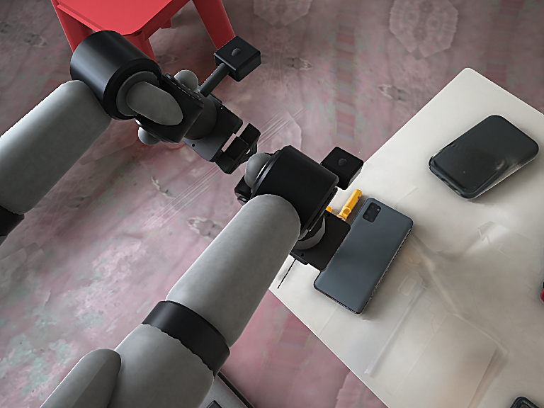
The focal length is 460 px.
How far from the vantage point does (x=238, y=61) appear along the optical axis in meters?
0.542

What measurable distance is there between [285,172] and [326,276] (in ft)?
0.951

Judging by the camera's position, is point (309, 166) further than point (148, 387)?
Yes

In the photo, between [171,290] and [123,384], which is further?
[171,290]

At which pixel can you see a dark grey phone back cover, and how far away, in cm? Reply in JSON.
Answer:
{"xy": [360, 263], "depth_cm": 64.3}

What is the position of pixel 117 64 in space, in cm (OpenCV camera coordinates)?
(-13.0, -11.8, 39.2)

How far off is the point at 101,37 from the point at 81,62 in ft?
0.095

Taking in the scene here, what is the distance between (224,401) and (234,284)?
0.857m

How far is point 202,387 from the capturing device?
301mm

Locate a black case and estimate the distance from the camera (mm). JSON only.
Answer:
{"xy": [471, 164], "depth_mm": 689}

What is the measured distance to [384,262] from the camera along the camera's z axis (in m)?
0.641

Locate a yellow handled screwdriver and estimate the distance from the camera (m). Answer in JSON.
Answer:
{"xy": [351, 200], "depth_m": 0.686}

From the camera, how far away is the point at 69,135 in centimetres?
39.9

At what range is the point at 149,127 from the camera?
447 millimetres

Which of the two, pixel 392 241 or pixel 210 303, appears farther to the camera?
pixel 392 241

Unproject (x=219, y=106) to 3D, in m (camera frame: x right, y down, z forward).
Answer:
(-0.064, -0.118, 0.562)

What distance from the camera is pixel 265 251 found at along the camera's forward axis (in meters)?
0.350

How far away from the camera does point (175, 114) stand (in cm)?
44.2

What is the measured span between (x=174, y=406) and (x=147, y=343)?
4.2cm

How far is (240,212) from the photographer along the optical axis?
0.375 meters
